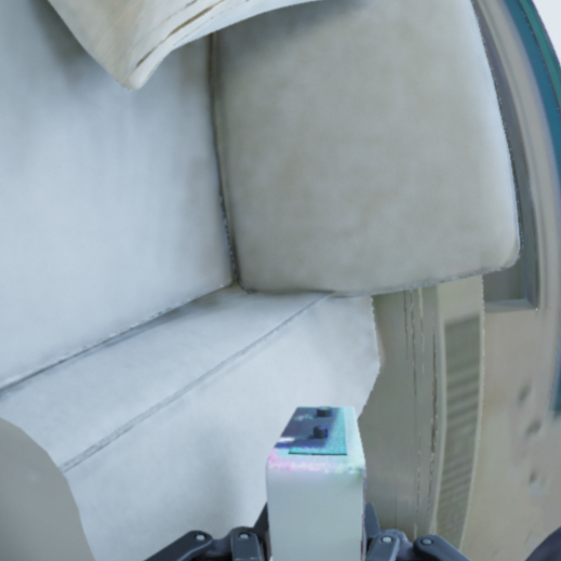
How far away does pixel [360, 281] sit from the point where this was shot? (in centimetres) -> ~41.1cm
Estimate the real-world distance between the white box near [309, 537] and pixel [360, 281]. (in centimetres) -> ~34.2cm
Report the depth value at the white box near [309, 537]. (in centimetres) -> ~10.5cm
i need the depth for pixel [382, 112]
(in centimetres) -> ~35.1cm
